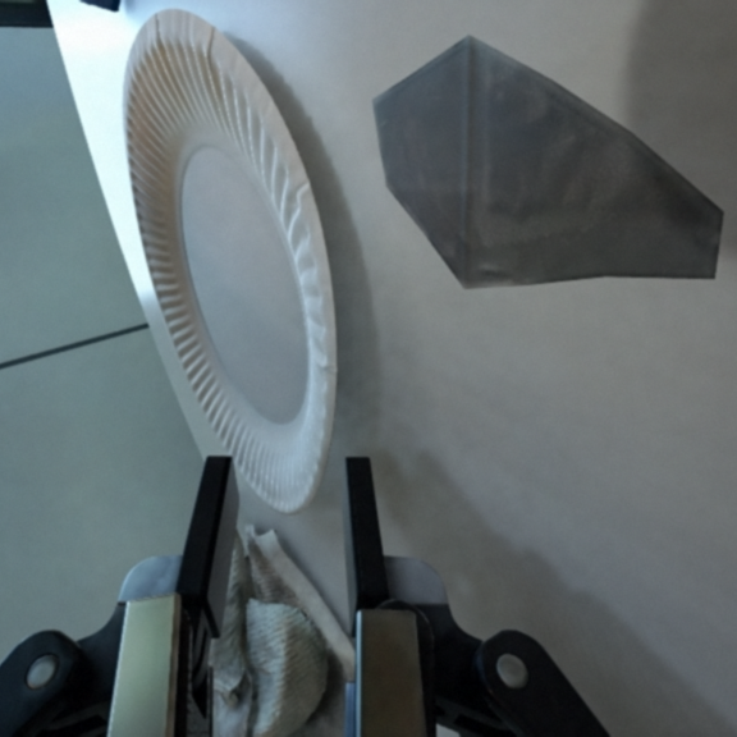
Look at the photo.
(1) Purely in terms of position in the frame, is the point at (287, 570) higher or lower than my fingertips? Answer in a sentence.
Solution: In the frame, the point at (287, 570) appears lower than the fingertips.
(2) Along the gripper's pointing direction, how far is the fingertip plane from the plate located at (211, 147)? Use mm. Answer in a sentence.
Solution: In the gripper's forward direction, the gap from the tips to the plate located at (211, 147) measures 128 mm.
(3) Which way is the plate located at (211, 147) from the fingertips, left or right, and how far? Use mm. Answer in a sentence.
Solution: The side offset from the fingertips to the plate located at (211, 147) works out to 37 mm left.
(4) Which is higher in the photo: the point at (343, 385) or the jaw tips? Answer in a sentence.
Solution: In the photo, the point at (343, 385) appears higher than the jaw tips.
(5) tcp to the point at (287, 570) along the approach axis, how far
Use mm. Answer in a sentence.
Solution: The gripper's remaining advance to be level with the point at (287, 570) is 63 mm.
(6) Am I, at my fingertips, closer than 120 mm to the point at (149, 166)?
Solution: Nope.
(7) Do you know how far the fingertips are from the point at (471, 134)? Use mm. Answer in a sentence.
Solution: Right now, the point at (471, 134) is 93 mm from the gripper tips.
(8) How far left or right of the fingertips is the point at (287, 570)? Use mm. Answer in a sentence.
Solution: Compared with the fingertips, the point at (287, 570) sits off to the side by 9 mm left.
